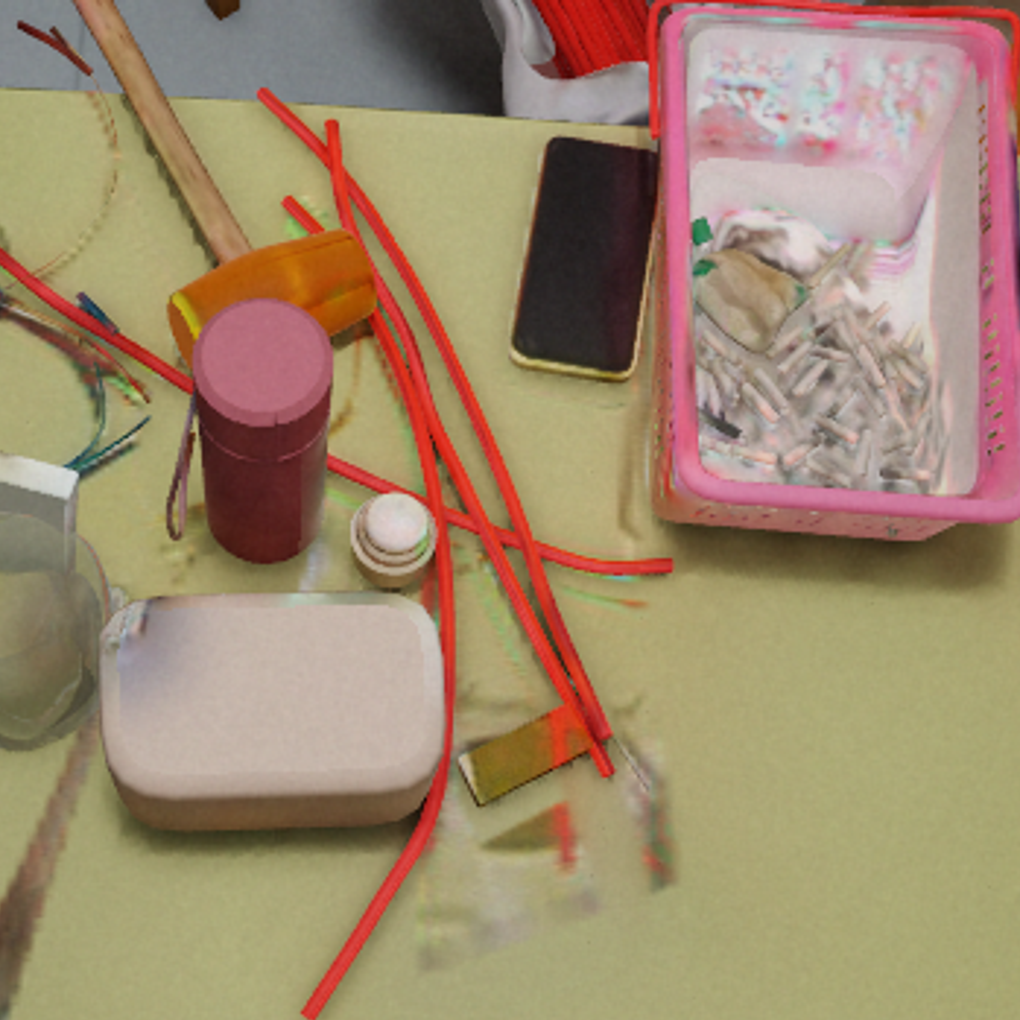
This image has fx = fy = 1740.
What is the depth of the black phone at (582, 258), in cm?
110.9
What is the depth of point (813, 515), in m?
1.02
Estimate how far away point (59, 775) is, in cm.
100.4
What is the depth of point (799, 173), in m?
1.14
